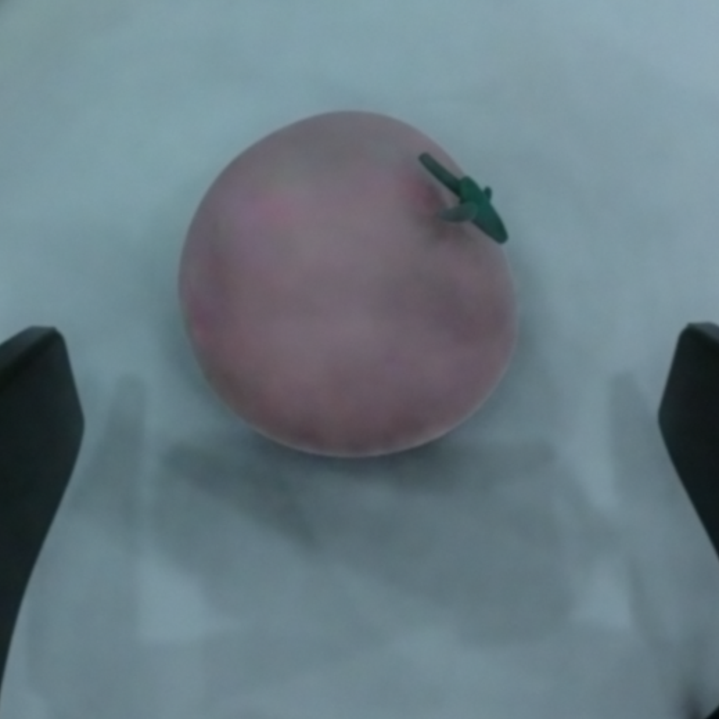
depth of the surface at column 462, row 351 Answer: It's 10.2 cm away.
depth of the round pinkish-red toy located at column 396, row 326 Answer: It's 9.6 cm away.
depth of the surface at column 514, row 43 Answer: It's 16.9 cm away.
